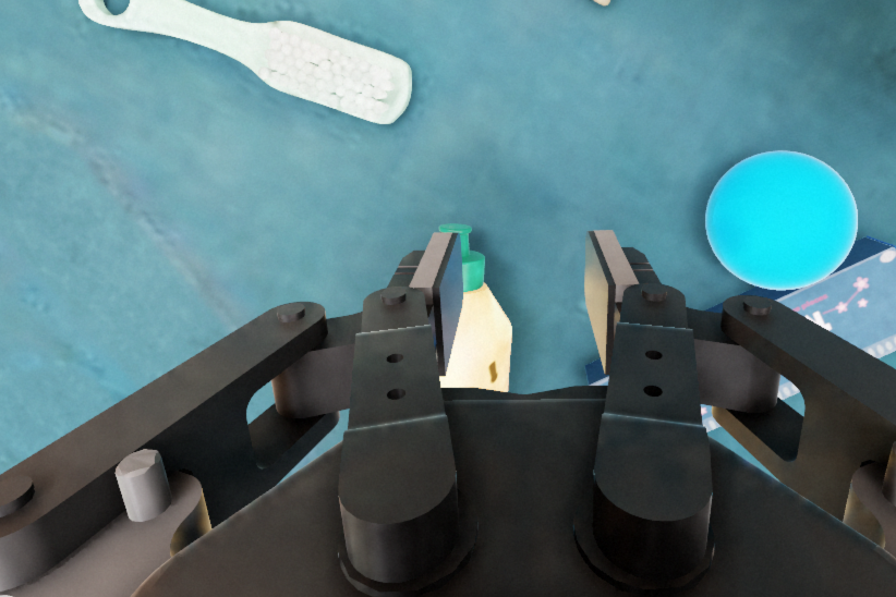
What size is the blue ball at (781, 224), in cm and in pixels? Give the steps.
Physical size ≈ 6.0 cm
Endpoints: (781, 150), (781, 289)
Size in pixels = 289 - 150 = 139 px
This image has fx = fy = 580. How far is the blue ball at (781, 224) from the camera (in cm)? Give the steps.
Depth = focal length × physical size / size in pixels = 580 × 6.0 / 139 = 25.0 cm
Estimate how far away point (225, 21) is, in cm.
27.8
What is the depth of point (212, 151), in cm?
29.8
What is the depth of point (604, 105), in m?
0.290
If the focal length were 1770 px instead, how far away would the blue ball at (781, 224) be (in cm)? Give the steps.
Depth = focal length × physical size / size in pixels = 1770 × 6.0 / 139 = 76.4 cm
